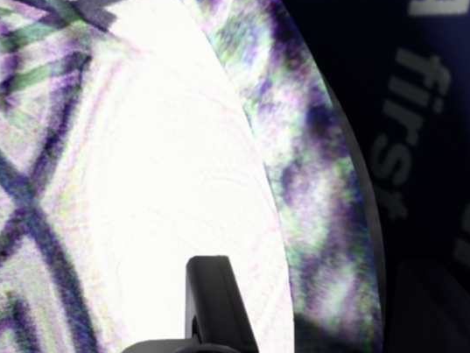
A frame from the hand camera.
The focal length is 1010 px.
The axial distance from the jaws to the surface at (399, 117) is 1.3 centimeters.
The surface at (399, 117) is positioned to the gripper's right.
